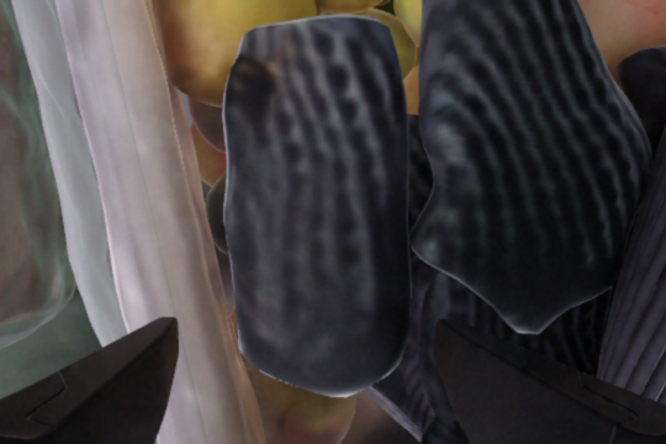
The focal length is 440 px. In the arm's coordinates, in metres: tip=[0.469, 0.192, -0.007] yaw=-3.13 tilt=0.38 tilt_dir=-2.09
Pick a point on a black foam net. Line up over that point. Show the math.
Black foam net: pixel (501, 139)
Where the gripper would land: (300, 333)
Gap right in the picture ≈ 0.045 m
Gap up in the picture ≈ 0.049 m
Picture right, in the arm's axes = (cos(yaw), sin(yaw)) = (cos(-3.13), sin(-3.13)) = (-1.000, -0.012)
Picture up, in the arm's axes = (-sin(yaw), cos(yaw)) = (0.012, -1.000)
Move = gap right × picture right + gap up × picture up = 0.045 × (-1.000, -0.012) + 0.049 × (0.012, -1.000) = (-0.044, -0.050) m
Target = tip + move = (0.469, 0.192) + (-0.044, -0.050) = (0.425, 0.142) m
Distance to move = √((-0.044)² + (-0.050)²) = 0.067 m
Lined up before the move (within 0.02 m)? 0.067 ≥ 0.02, so no
